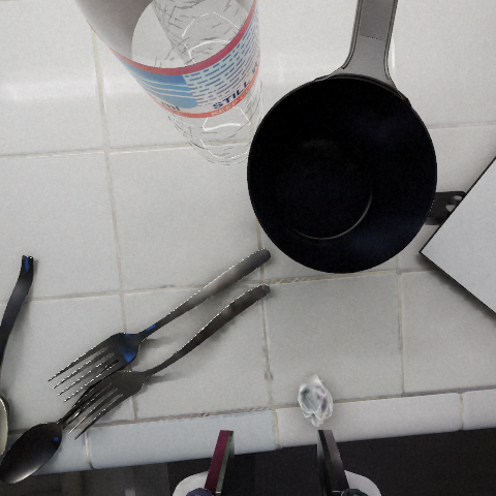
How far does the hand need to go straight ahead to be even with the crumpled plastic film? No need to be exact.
About 6 centimetres.
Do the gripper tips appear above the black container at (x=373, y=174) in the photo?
No.
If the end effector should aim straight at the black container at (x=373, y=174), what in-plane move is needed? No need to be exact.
Right: 6 centimetres; up: 15 centimetres.
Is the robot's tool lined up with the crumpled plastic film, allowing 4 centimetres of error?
Yes.
